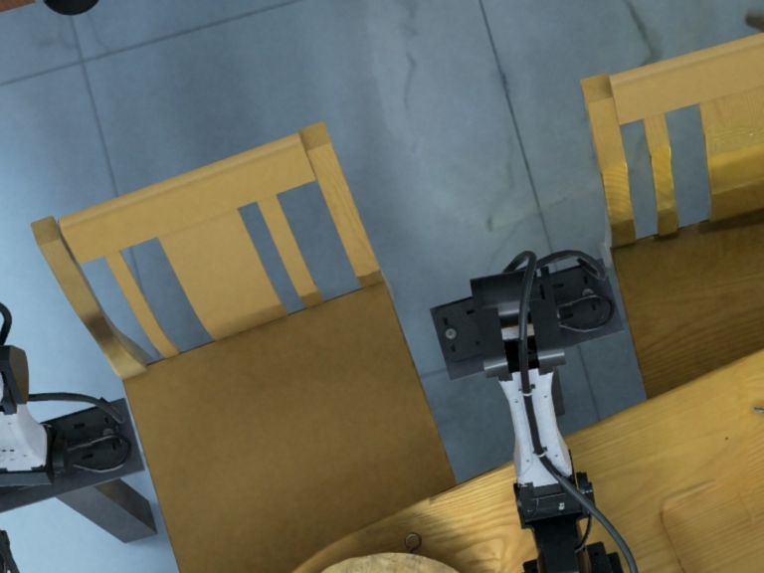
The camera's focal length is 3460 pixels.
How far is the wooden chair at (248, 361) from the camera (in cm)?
468.7
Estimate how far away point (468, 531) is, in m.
4.261
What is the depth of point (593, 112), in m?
4.218
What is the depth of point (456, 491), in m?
4.271
